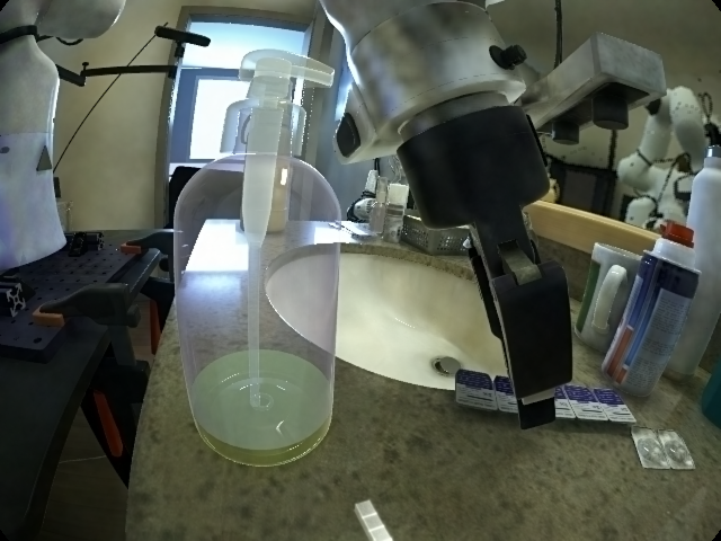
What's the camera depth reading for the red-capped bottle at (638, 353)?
17.5 cm.
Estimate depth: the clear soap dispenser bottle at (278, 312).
9.7 cm.
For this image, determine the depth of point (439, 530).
9.4 cm.
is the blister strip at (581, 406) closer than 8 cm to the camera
No.
